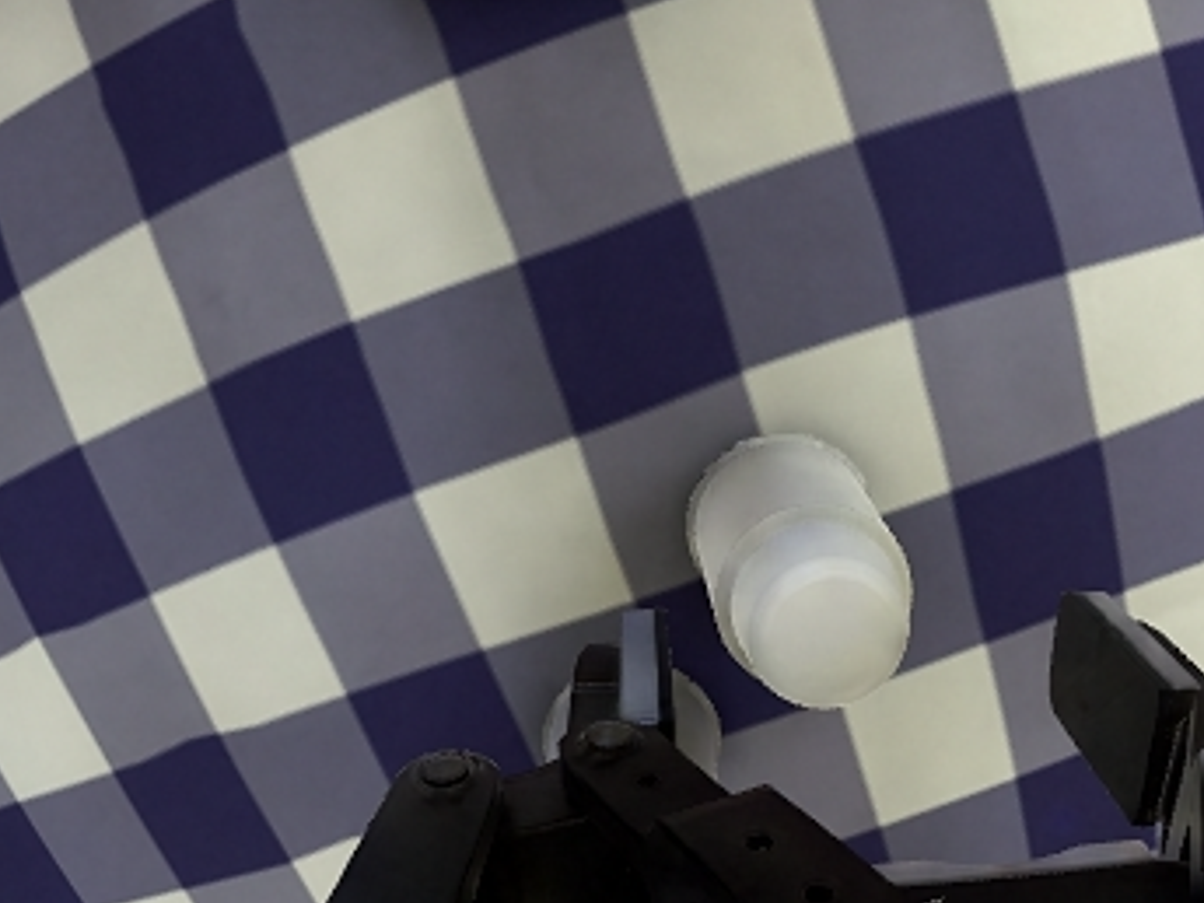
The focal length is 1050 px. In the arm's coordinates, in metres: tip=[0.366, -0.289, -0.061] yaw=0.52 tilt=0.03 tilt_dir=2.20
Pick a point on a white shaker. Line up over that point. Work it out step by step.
White shaker: at (806, 547)
Going straight down, the gripper lands at: (846, 610)
Gap right in the picture: about -0.006 m
Gap up in the picture: about 0.009 m
Picture right, in the arm's axes = (cos(yaw), sin(yaw)) = (cos(0.52), sin(0.52)) = (0.868, 0.497)
Picture up, in the arm's axes = (-sin(yaw), cos(yaw)) = (-0.497, 0.868)
Move = gap right * picture right + gap up * picture up = -0.006 * (0.868, 0.497) + 0.009 * (-0.497, 0.868) = (-0.010, 0.005) m
New position = tip + move = (0.366, -0.289) + (-0.010, 0.005) = (0.356, -0.284) m
Distance to move = sqrt((-0.010)^2 + 0.005^2) = 0.011 m
Lined up to begin with (within 0.02 m)? 0.011 < 0.02, so yes
